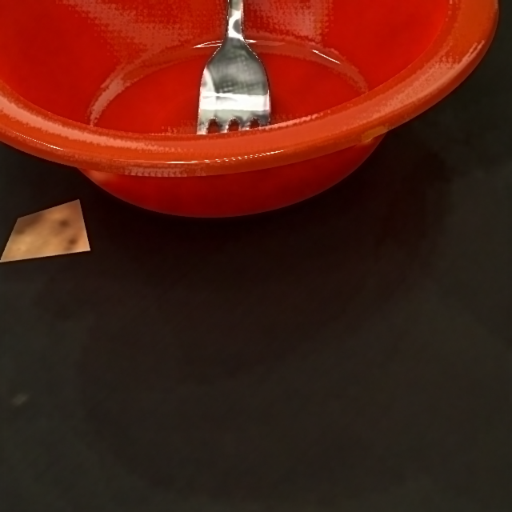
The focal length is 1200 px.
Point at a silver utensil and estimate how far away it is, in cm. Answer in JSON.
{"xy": [241, 86], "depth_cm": 41.3}
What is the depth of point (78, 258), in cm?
37.1
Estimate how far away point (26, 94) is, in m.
0.391
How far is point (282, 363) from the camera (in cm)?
33.1
